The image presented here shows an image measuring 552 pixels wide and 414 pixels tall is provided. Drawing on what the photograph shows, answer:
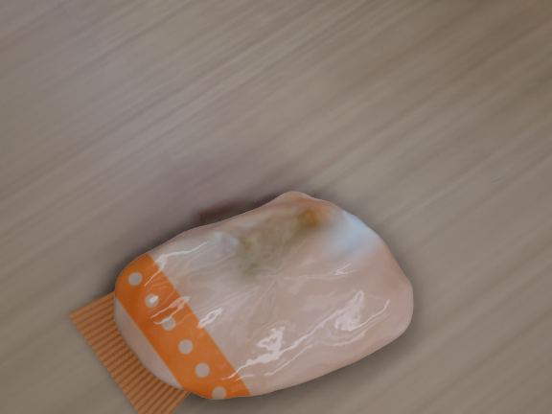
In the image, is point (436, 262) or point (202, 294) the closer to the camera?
point (202, 294)

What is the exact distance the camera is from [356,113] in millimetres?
589

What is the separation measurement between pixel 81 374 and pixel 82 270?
2.10 inches

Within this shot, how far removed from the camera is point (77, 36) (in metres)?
0.583

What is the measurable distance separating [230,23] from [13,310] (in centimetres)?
19.7

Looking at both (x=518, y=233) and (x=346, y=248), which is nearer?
(x=346, y=248)

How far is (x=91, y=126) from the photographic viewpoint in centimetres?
57.1

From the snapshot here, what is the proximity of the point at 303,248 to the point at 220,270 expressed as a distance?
4.3 centimetres

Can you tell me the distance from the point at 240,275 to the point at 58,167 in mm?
117

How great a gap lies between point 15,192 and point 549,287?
0.289 meters

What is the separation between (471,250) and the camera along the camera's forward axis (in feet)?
1.891

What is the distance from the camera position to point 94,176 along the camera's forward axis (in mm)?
564

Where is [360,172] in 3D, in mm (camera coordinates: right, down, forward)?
(46, -19, 581)

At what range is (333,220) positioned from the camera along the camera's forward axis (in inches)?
21.43

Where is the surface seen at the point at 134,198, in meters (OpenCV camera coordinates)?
(-0.075, -0.004, 0.564)

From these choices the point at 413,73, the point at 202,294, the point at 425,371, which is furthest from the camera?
the point at 413,73

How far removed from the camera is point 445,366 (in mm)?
559

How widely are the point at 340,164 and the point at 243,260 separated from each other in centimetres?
8.7

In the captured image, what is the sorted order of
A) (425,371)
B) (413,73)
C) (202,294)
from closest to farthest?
(202,294) → (425,371) → (413,73)

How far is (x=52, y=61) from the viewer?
578 millimetres

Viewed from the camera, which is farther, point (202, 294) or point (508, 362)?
point (508, 362)

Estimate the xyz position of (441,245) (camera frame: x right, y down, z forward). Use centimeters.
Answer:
(8.9, 2.1, 57.5)

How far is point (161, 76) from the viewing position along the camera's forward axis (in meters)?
0.582
